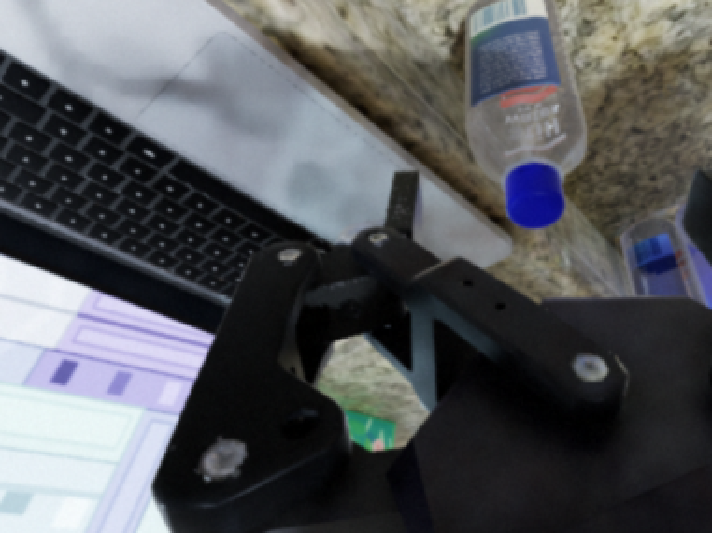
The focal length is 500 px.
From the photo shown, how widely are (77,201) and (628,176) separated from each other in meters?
0.43

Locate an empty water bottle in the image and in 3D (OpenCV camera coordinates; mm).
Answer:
[505, 94], at (77, -88, 238)

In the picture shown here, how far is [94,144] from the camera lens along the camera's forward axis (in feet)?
1.00

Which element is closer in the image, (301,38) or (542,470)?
(542,470)

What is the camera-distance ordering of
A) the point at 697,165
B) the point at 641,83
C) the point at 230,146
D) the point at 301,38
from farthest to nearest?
1. the point at 697,165
2. the point at 641,83
3. the point at 230,146
4. the point at 301,38

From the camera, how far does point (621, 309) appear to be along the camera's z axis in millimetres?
90

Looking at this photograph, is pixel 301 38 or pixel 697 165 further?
pixel 697 165

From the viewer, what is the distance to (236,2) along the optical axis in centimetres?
23.7

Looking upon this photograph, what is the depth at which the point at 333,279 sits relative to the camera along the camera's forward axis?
11.3 cm

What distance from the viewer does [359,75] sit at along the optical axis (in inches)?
10.19

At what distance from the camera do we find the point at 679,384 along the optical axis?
73 millimetres

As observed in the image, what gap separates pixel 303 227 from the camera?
1.129ft

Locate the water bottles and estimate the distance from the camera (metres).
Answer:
(651, 249), 0.444 metres

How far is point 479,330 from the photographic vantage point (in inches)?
3.17

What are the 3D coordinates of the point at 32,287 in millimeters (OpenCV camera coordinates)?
(-186, 7, 371)

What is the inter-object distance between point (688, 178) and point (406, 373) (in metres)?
0.44

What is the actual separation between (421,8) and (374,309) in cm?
29.1

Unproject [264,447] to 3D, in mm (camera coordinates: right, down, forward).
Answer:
(-10, 23, 74)

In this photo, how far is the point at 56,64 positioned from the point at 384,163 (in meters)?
0.16
